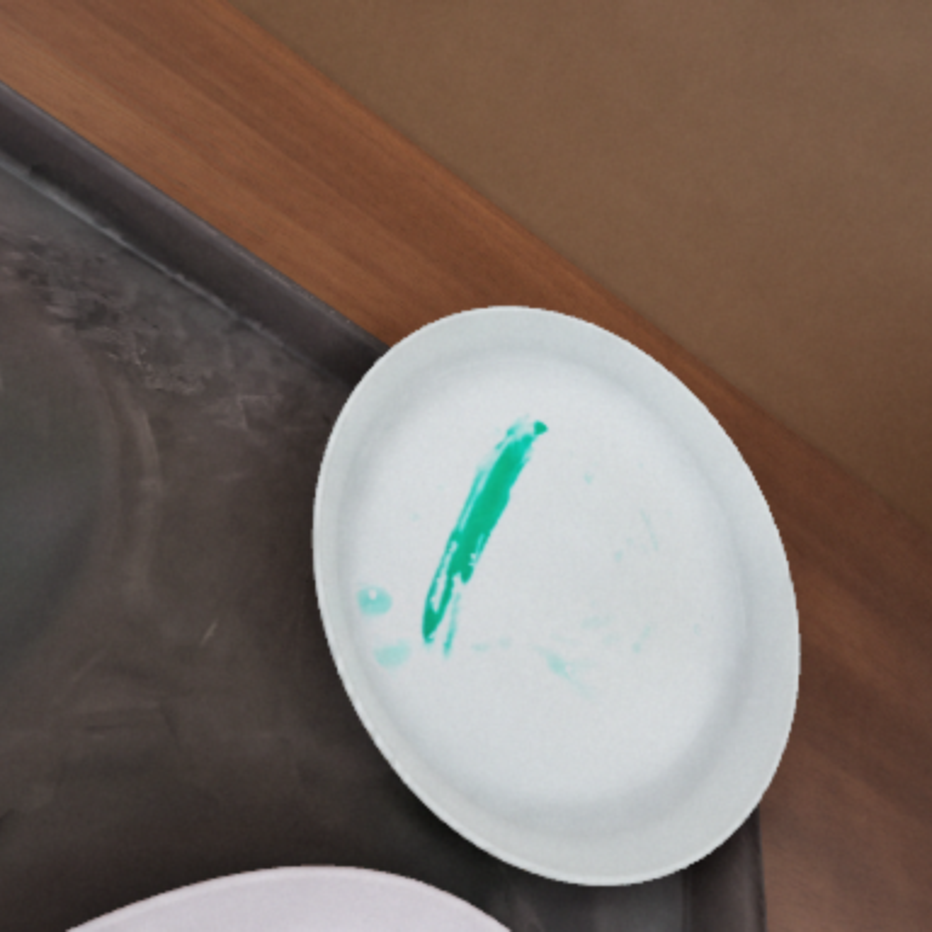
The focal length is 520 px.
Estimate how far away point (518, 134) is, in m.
0.311
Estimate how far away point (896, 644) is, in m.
0.318
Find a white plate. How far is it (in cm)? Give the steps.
Pixel: (564, 658)
Endpoints: (434, 323), (678, 871)
Size in the image = √((678 − 434)² + (871 − 323)²) = 600 px
Actual size ≈ 18.1 cm
Distance = focal length × actual size ÷ size in the image = 520 × 18.1 ÷ 600 = 15.7 cm
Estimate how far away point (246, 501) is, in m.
0.152
